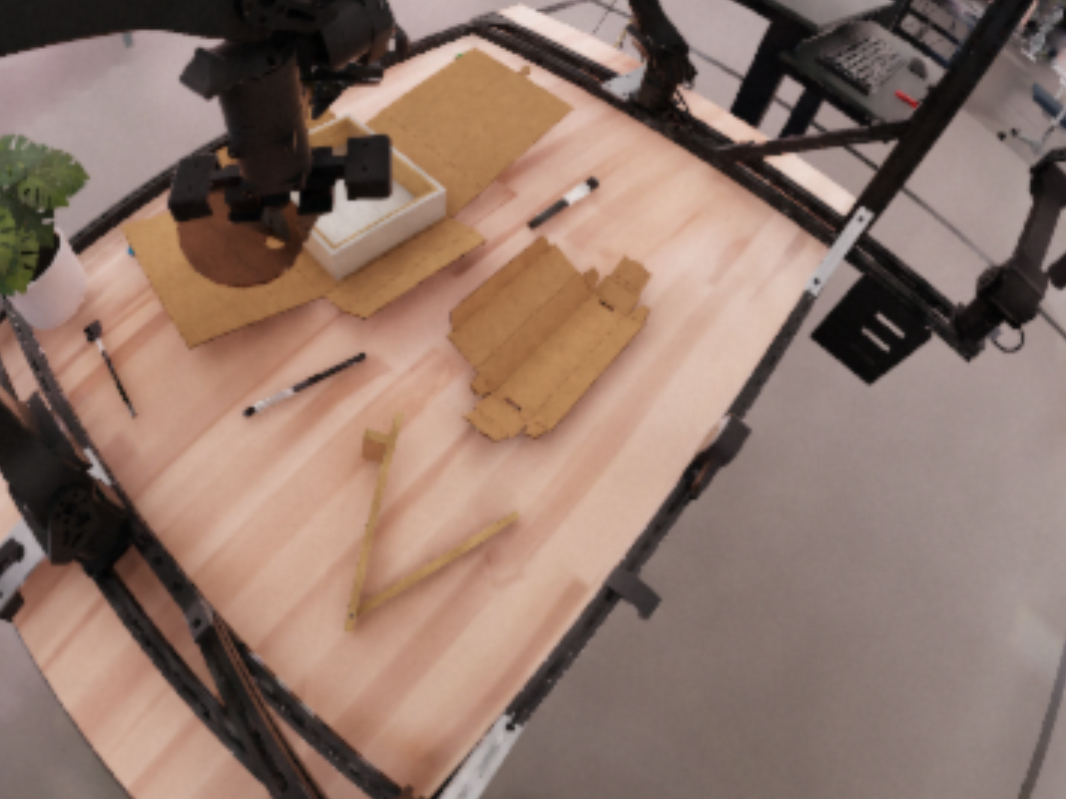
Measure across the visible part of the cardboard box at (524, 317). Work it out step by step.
Real span ≈ 14.7 cm
Edge pixels: (483, 281), (595, 379)
Apparent span = √((595 - 483)² + (379 - 281)²) = 149 px
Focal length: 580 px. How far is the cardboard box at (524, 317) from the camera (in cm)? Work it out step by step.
Distance = focal length × real span / apparent span = 580 × 14.7 / 149 = 57.2 cm
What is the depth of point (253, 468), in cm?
46.3
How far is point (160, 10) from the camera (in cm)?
19.0
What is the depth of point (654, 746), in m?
1.139
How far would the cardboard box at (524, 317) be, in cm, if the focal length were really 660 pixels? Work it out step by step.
Distance = focal length × real span / apparent span = 660 × 14.7 / 149 = 65.1 cm
